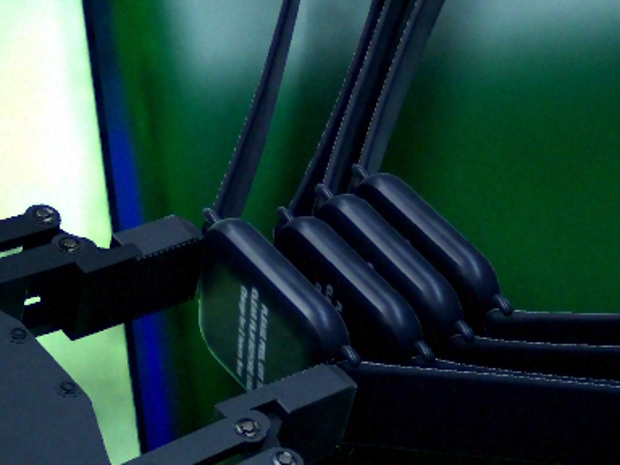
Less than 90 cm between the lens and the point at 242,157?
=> Yes.
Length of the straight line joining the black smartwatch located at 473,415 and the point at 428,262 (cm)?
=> 3.5 cm.
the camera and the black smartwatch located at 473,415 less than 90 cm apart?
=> Yes.
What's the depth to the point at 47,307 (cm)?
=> 58.4 cm.
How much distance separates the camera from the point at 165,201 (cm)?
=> 64.8 cm.
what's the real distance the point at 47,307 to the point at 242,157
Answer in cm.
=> 5.5 cm.
